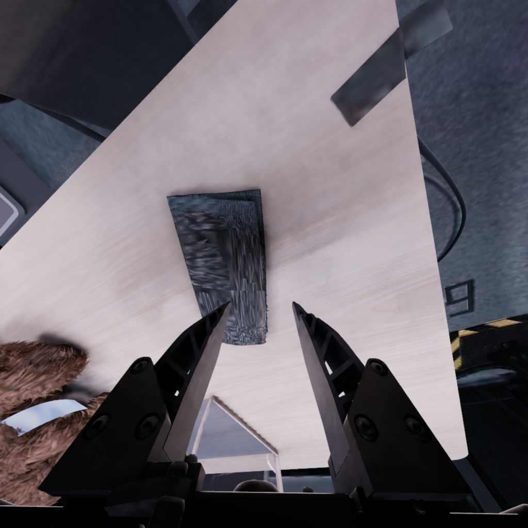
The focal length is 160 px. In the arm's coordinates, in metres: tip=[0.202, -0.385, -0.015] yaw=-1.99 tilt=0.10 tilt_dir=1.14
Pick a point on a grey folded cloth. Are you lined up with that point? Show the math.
Grey folded cloth: pixel (223, 247)
Going straight down, the gripper lands at: (265, 283)
Offset right in the image ≈ -0.034 m
Offset up in the image ≈ 0.036 m
Image right, in the arm's axes = (cos(yaw), sin(yaw)) = (cos(-1.99), sin(-1.99)) = (-0.407, -0.913)
Image up, in the arm's axes = (-sin(yaw), cos(yaw)) = (0.913, -0.407)
Move = offset right × image right + offset up × image up = -0.034 × (-0.407, -0.913) + 0.036 × (0.913, -0.407) = (0.047, 0.016) m
Target = tip + move = (0.202, -0.385) + (0.047, 0.016) = (0.249, -0.369) m
Distance to move = √(0.047² + 0.016²) = 0.050 m
Lined up (within 0.02 m)? 0.050 ≥ 0.02, so no
